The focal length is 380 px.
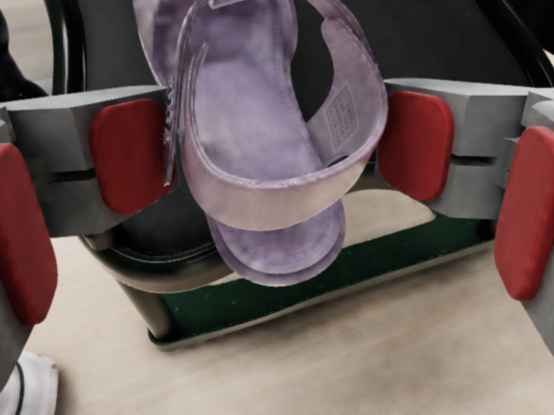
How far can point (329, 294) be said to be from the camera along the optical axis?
0.260 metres

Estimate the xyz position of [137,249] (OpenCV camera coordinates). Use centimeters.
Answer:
(-6.6, 2.0, 18.2)

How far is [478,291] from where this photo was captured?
0.263 m

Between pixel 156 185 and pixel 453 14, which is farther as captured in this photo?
pixel 453 14

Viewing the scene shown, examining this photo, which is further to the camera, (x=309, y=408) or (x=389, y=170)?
(x=309, y=408)

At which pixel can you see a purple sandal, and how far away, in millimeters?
[240,142], 152 millimeters

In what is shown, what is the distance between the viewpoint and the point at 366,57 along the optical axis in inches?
4.70

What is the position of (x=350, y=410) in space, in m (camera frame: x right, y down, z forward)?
(0.043, 0.118, 0.219)

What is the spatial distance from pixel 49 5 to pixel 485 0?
25.8 cm

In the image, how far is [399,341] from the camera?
0.798 feet

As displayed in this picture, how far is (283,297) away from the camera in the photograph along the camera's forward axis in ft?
0.874

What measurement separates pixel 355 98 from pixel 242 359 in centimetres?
18.2

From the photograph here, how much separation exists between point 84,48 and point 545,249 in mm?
233

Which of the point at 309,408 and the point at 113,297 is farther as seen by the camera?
the point at 113,297

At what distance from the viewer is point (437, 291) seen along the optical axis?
10.43 inches

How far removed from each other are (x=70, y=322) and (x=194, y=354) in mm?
94

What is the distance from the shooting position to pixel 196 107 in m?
0.159

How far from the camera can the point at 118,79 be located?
20.9 centimetres
